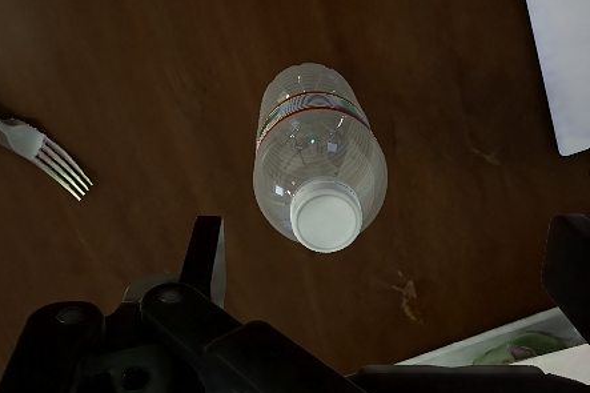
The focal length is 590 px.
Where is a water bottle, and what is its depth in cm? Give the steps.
Pixel: (326, 129)
Edge pixels: (255, 158), (377, 142)
Span in pixels = √((377 - 255)² + (158 - 142)²) = 123 px
Physical span ≈ 5.5 cm
Distance from the camera = focal length · physical span / span in pixels = 590 · 5.5 / 123 = 26.4 cm
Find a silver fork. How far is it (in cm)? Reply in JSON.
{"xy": [24, 139], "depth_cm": 42.6}
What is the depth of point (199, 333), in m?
0.10
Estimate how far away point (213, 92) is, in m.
0.41
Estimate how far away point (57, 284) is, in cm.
48.0
